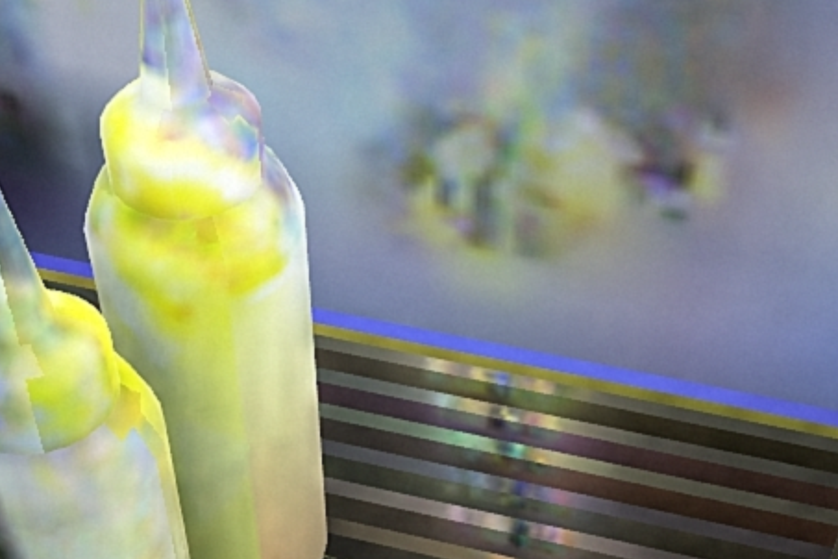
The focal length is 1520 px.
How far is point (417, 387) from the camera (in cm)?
51.6
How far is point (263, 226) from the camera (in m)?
0.34
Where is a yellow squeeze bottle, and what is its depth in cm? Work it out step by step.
Location: (230, 310)
Edge pixels: (98, 293), (307, 248)
Apparent size = √((307 - 98)² + (293 - 248)²) = 214 px
Physical size ≈ 5.0 cm
Distance from the camera = focal length × physical size / apparent size = 1520 × 5.0 / 214 = 35.5 cm
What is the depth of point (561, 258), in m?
0.66
